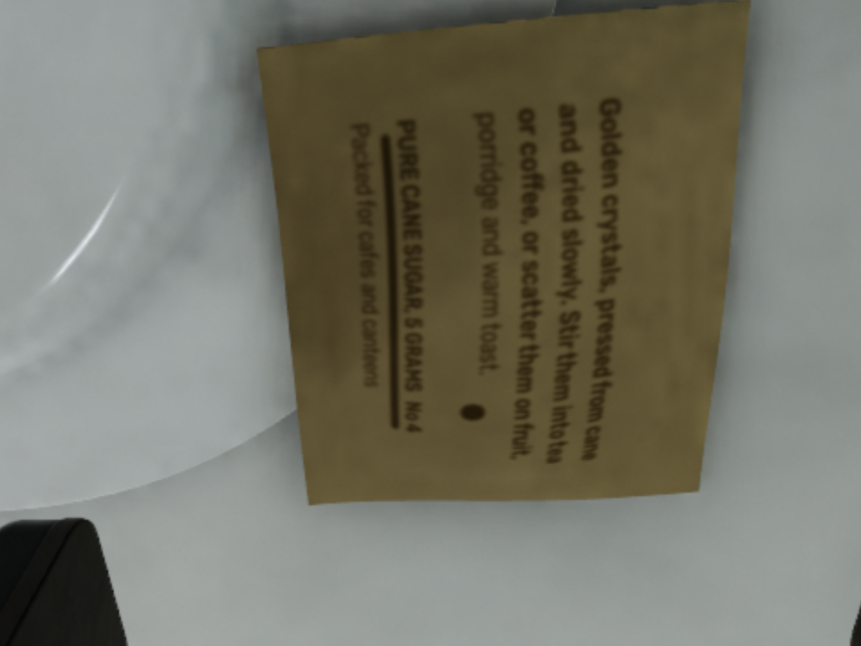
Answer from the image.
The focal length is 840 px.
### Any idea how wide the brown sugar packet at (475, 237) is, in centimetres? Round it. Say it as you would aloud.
Five centimetres.

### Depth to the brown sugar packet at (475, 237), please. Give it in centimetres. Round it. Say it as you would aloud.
Nine centimetres.

